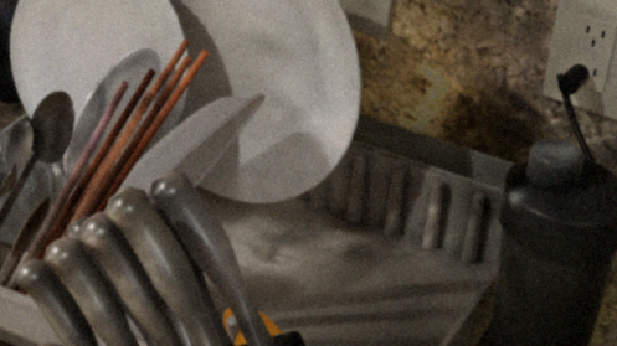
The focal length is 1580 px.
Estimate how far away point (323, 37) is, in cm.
131.1
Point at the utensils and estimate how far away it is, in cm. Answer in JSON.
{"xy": [52, 115], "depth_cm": 115.9}
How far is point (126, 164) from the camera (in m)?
1.128
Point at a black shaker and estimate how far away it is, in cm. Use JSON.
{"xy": [555, 256], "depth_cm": 114.1}
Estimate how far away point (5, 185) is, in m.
1.140
